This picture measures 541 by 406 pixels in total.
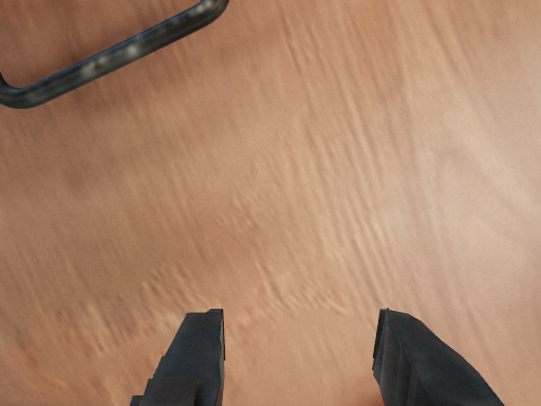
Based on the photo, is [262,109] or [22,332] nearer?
[262,109]

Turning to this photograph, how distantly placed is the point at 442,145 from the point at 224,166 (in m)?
0.102

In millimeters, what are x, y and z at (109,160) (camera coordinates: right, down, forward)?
(-77, -20, 218)

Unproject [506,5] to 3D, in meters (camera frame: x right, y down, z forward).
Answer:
(0.103, -0.086, 0.198)

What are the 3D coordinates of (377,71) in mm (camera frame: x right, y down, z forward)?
(48, -59, 205)

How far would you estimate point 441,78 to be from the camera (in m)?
0.205

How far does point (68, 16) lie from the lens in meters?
0.206

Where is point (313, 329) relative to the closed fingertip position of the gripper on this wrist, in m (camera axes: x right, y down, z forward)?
(0.012, 0.020, 0.079)

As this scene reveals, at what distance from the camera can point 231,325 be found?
23.1 centimetres

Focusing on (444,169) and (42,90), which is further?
(444,169)

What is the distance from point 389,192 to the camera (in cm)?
21.5

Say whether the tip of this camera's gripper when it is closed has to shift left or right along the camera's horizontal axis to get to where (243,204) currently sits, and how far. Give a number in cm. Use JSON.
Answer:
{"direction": "left", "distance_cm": 2.3}

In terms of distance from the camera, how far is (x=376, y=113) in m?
0.209

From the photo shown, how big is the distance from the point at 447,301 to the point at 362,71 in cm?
11.8

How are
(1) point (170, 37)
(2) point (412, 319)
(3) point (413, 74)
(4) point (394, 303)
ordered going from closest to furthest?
(2) point (412, 319), (1) point (170, 37), (3) point (413, 74), (4) point (394, 303)

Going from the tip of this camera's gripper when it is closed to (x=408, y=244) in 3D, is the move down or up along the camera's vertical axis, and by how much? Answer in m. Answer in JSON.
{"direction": "up", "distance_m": 0.024}

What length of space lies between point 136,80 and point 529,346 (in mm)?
230

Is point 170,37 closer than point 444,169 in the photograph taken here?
Yes

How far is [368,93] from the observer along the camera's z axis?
8.16 inches

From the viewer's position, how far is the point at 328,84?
0.207 metres

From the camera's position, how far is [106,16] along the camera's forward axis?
0.206 m

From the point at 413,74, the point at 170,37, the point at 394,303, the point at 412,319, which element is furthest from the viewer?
the point at 394,303

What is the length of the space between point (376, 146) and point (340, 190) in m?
0.026

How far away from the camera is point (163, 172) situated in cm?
21.8

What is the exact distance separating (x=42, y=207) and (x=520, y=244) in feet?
0.760

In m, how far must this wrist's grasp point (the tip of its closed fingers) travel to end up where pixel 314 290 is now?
0.077

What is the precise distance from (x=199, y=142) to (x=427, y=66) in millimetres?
109
